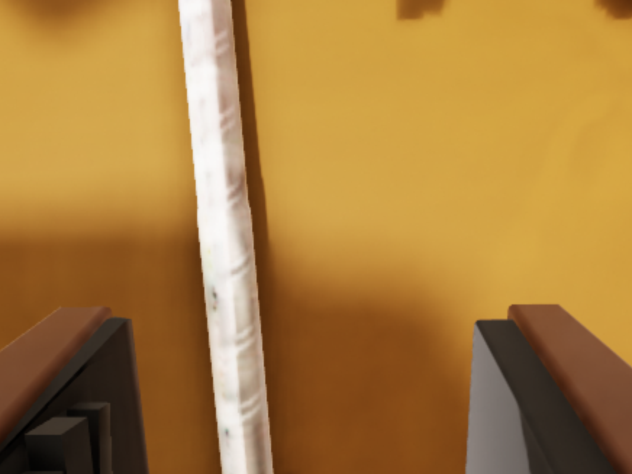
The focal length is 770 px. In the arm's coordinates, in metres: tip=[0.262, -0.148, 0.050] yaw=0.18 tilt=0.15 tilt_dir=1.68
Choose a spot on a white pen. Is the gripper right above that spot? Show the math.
White pen: at (215, 194)
Spot straight below the gripper: (322, 305)
Offset right in the image ~ -0.018 m
Offset up in the image ~ 0.022 m
Image right, in the arm's axes = (cos(yaw), sin(yaw)) = (cos(0.18), sin(0.18)) = (0.984, 0.179)
Image up, in the arm's axes = (-sin(yaw), cos(yaw)) = (-0.179, 0.984)
Move = offset right * image right + offset up * image up = -0.018 * (0.984, 0.179) + 0.022 * (-0.179, 0.984) = (-0.022, 0.018) m
Target = tip + move = (0.262, -0.148) + (-0.022, 0.018) = (0.240, -0.130) m
Distance to move = sqrt((-0.022)**2 + 0.018**2) = 0.028 m
Lined up (within 0.02 m)? 0.028 >= 0.02, so no
